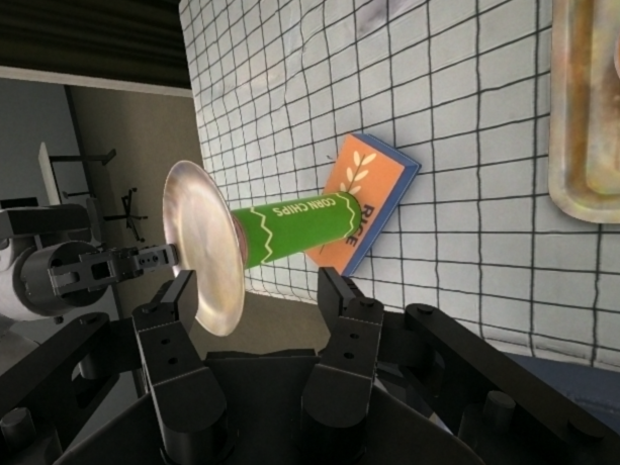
the depth at the round plate @ 213,245? Round it.
=> About 22 cm from the camera.
the depth at pixel 348,163? Round it.
=> About 43 cm from the camera.
the depth at pixel 433,426? Round it.
=> About 6 cm from the camera.
the depth at the green chips can @ 272,241? Round it.
=> About 31 cm from the camera.
the depth at pixel 67,333? Round it.
=> About 8 cm from the camera.
the depth at pixel 192,216? Round it.
=> About 24 cm from the camera.
Does pixel 293,92 fall at a range of less than 20 cm from the camera? Answer yes or no.
=> no
Measure the round plate @ 213,245 to the green chips can @ 272,241, straight line. Round it.
=> Looks like 10 cm.
